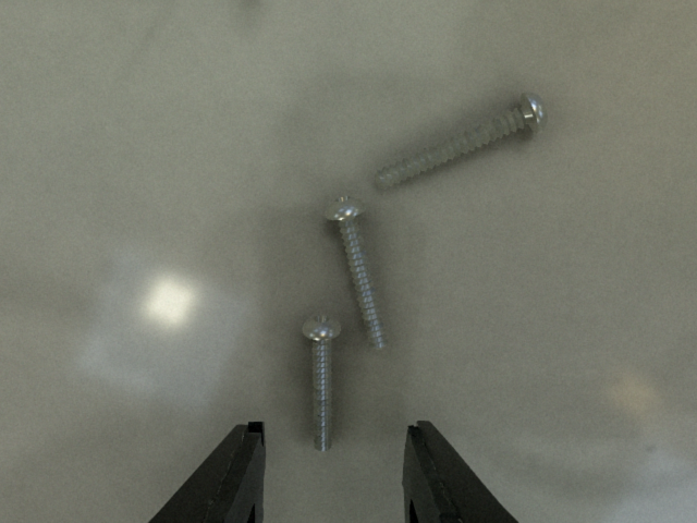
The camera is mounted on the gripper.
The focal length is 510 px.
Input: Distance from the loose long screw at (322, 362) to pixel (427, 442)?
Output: They're about 1.2 inches apart.
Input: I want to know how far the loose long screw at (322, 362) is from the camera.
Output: The camera is 4.2 inches from the loose long screw at (322, 362).
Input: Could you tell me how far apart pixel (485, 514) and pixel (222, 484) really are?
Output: I'd say 1.4 inches.
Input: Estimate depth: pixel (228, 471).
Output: It's about 3.1 inches away.
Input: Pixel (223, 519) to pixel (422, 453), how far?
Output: 1.3 inches or so.
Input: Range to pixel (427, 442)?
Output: I'd say 3.4 inches.
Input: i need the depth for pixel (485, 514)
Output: That's 2.5 inches.
